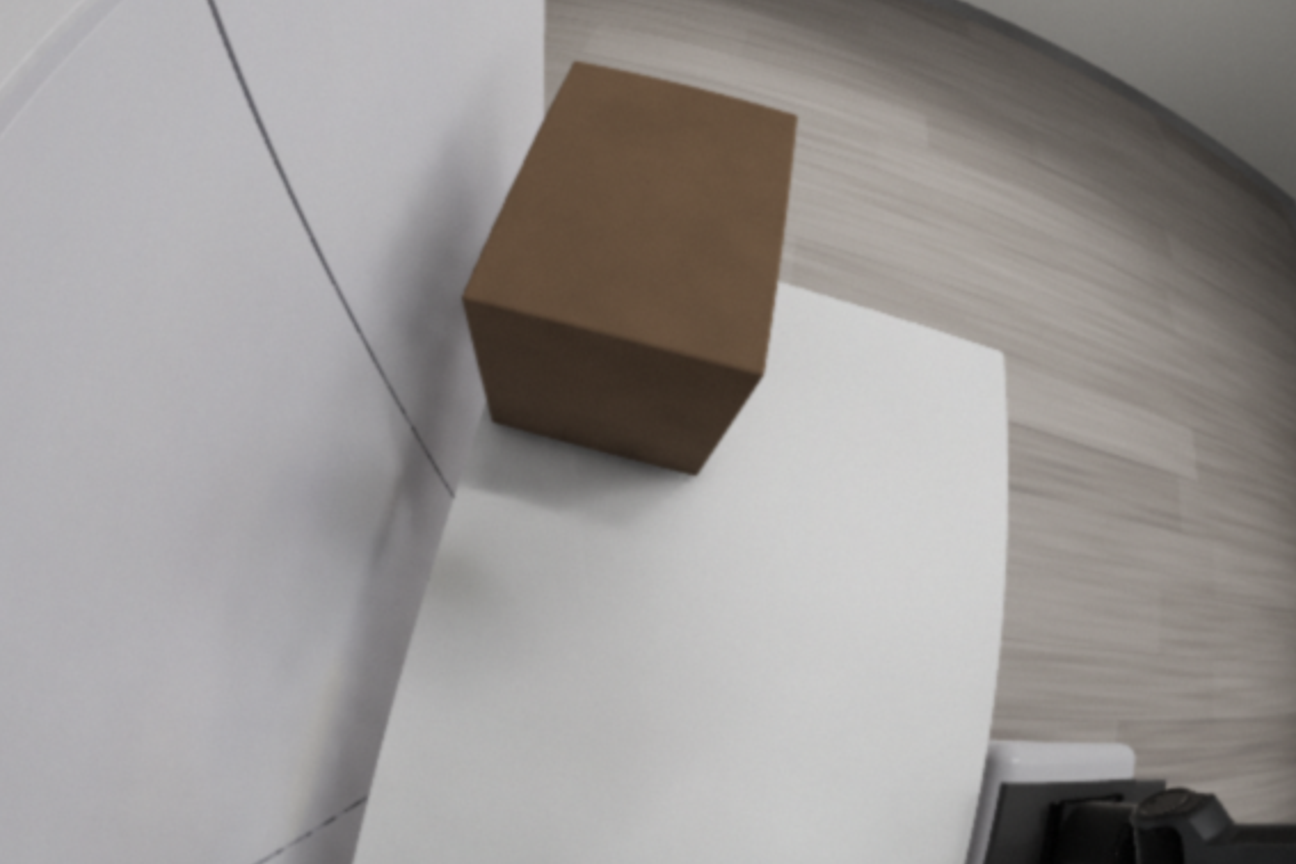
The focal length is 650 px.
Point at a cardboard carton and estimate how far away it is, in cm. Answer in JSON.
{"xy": [677, 257], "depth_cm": 43.4}
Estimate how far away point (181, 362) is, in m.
0.242
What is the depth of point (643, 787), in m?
0.478
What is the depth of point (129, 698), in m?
0.222
